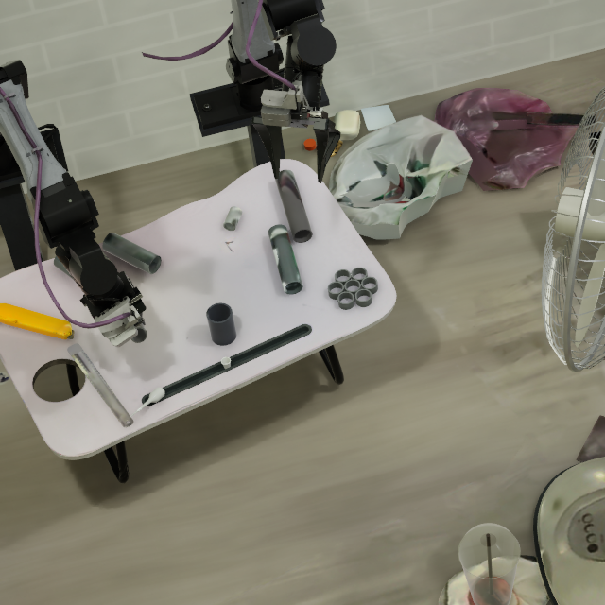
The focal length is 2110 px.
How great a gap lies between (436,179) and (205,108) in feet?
1.441

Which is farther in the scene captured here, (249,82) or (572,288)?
(249,82)

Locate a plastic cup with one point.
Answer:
(490, 584)

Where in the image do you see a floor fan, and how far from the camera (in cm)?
(585,204), 258.6 cm

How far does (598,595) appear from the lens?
3.204m

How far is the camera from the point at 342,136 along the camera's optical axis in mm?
3920

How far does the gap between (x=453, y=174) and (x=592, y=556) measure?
82.8cm

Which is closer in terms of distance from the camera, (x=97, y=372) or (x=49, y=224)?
(x=49, y=224)

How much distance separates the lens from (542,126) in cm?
388.2

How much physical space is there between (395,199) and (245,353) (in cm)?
63.3

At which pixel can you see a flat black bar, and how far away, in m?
(575, 119), 3.866 m

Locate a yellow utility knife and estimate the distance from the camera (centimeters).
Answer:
(7,318), 337.8 centimeters

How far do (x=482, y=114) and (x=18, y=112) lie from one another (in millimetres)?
1056

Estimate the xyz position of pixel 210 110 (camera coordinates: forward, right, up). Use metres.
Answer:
(3.611, -0.157, 0.329)

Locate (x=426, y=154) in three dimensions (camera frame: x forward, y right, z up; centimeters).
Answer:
(378.0, 22.2, 26.5)

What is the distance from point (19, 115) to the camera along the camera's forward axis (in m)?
3.132

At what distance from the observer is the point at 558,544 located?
3.274m

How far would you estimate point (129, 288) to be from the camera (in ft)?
10.406

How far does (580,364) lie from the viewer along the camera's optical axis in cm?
274.7

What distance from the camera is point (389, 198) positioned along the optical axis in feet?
12.540

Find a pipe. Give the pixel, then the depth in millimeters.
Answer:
(146,259), 3404 millimeters
